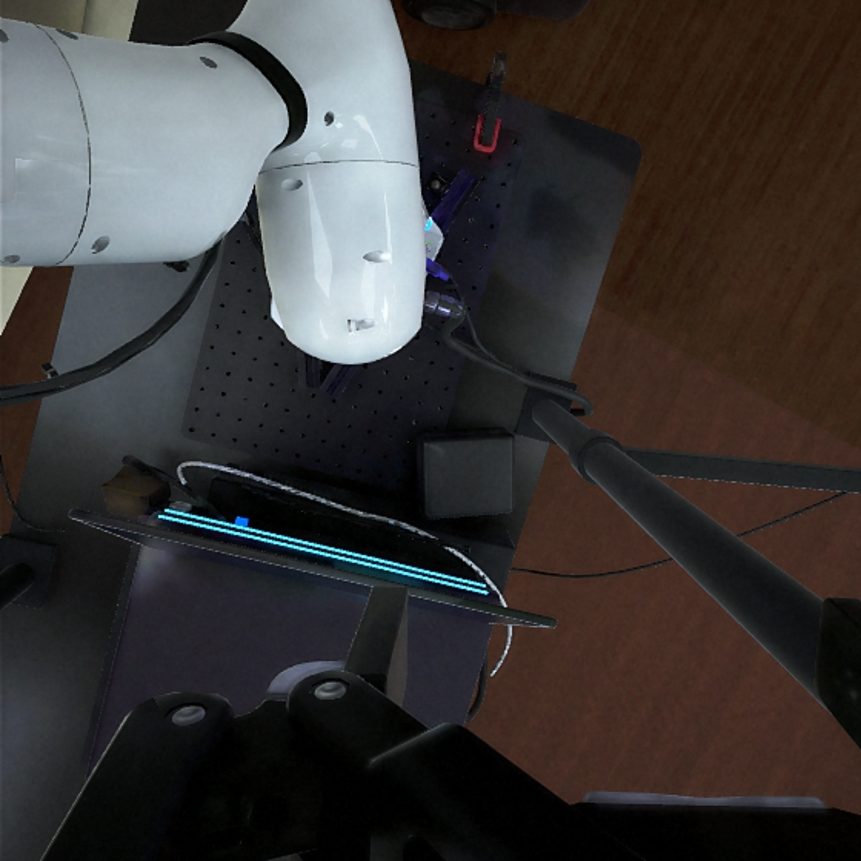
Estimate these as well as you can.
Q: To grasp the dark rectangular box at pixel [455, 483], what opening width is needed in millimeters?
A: 118 mm
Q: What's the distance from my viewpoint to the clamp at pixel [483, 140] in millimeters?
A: 859 mm
